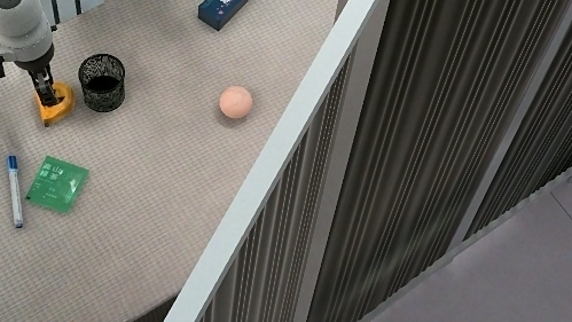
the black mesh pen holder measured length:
0.1 meters
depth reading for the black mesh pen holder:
2.3 meters
